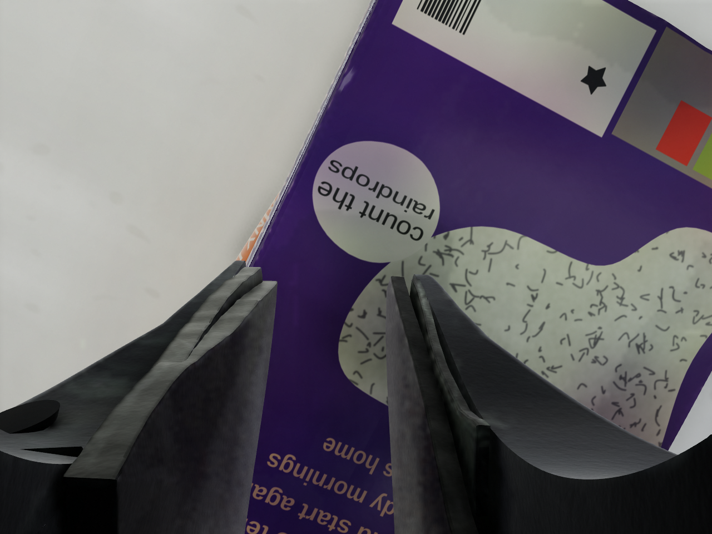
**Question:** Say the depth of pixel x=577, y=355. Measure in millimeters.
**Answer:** roughly 223 millimeters

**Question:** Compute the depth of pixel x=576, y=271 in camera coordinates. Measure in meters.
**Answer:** roughly 0.219 meters

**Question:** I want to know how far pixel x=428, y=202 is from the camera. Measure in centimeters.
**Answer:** roughly 21.0 centimeters

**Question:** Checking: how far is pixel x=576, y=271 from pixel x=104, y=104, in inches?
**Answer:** roughly 5.7 inches

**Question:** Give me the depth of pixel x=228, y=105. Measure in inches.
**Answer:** roughly 9.7 inches

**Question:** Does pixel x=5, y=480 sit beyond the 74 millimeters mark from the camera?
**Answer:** no

